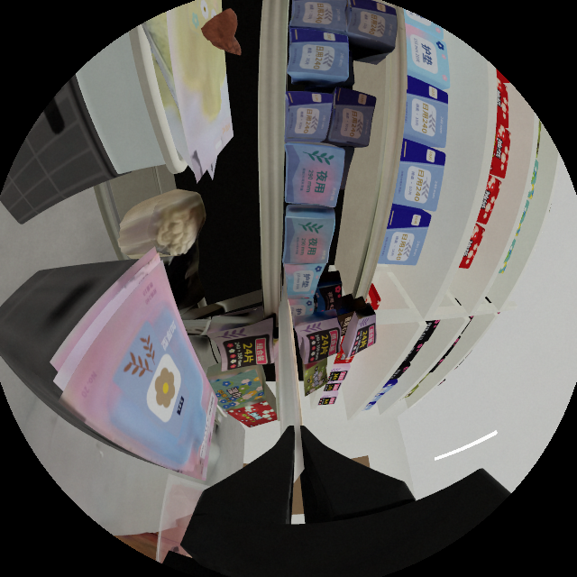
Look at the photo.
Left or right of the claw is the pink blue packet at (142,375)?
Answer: left
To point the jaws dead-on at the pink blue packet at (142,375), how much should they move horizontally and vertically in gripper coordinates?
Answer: 6.9 in left, then 0.9 in down
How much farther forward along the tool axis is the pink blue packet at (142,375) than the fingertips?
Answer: around 3.8 in
